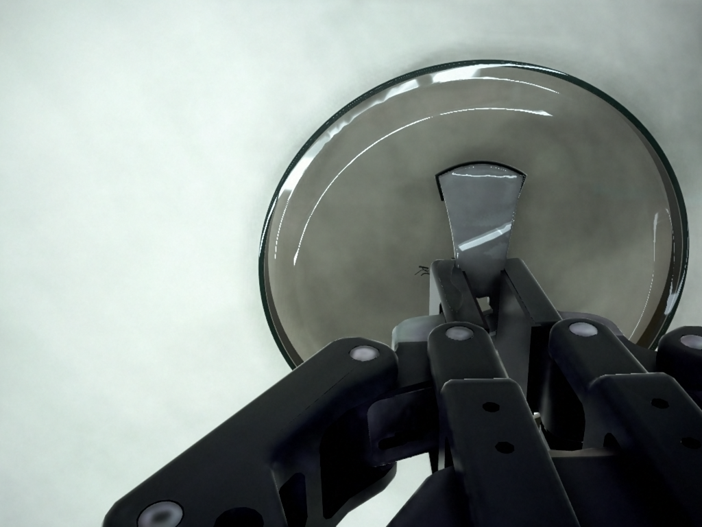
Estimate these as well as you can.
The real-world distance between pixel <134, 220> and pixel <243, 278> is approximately 3.3 cm.
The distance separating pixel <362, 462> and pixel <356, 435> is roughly 0.6 cm.
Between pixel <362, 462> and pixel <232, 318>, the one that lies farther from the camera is pixel <232, 318>.
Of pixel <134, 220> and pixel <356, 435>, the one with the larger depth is pixel <134, 220>.
